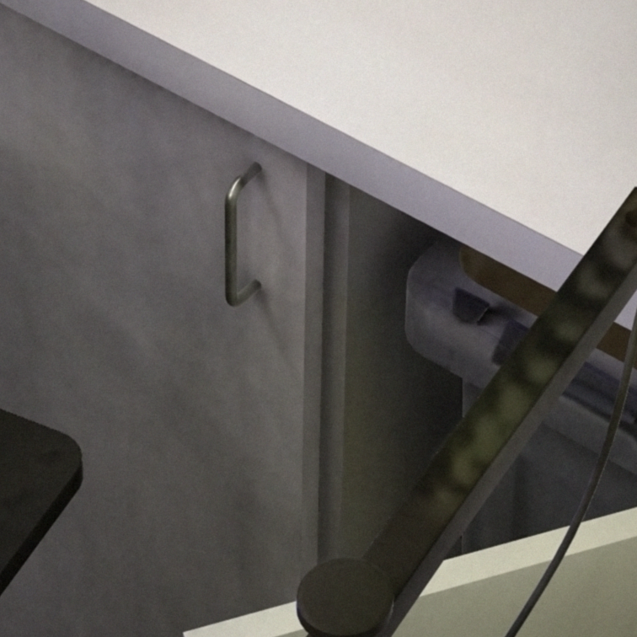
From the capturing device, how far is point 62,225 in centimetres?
216.7

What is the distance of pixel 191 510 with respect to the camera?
227.5 centimetres

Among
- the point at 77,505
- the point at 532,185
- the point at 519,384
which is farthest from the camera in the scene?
the point at 77,505

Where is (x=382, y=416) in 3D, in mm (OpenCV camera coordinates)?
(43, 66, 2190)

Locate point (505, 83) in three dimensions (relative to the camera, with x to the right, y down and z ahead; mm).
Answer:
(110, -138, 1914)

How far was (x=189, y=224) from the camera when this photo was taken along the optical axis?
6.809 feet

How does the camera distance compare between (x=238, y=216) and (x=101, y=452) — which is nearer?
(x=238, y=216)

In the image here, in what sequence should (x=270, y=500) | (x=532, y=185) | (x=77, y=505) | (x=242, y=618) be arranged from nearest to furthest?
(x=242, y=618) < (x=532, y=185) < (x=270, y=500) < (x=77, y=505)

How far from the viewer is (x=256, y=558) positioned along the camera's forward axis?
2259 millimetres

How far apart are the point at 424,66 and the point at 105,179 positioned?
10.86 inches

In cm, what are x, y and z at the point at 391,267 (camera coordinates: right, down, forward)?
(4.7, -3.3, 209.3)

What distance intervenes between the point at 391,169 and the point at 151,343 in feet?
1.181

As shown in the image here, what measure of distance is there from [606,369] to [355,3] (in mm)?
269

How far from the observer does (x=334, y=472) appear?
7.159 feet

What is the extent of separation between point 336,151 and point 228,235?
0.437ft

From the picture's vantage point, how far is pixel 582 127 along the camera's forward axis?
188.7 cm

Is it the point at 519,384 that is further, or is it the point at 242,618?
the point at 242,618

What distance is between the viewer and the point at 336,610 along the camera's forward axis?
1249 mm

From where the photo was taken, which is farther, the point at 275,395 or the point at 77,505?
the point at 77,505

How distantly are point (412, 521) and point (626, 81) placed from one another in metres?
0.666

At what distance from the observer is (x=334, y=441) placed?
2160mm

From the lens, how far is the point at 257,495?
7.254ft

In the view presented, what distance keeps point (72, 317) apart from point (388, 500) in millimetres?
255
